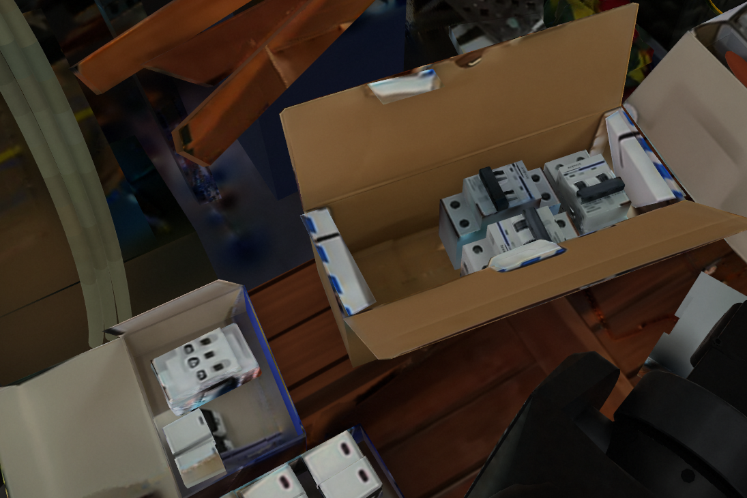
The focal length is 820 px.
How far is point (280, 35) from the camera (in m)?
0.790
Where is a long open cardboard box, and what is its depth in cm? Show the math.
Location: (549, 89)
Opposite edges: (467, 52), (556, 298)
Size in pixels = sqrt((556 - 467)^2 + (298 - 52)^2) = 262 px
Physical size ≈ 18.4 cm
Depth = focal length * physical size / size in pixels = 820 * 18.4 / 262 = 57.6 cm
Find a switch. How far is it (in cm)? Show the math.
Location: (340, 458)
Opposite edges: (311, 476), (360, 449)
Size in pixels = sqrt((360 - 311)^2 + (476 - 449)^2) = 56 px
Physical size ≈ 3.9 cm
Depth = focal length * physical size / size in pixels = 820 * 3.9 / 56 = 57.1 cm
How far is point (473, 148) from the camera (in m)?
0.637
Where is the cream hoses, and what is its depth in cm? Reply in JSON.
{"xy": [55, 102], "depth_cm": 82.4}
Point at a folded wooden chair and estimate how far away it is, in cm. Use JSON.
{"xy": [305, 15], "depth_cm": 80.1}
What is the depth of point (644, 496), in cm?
22.2
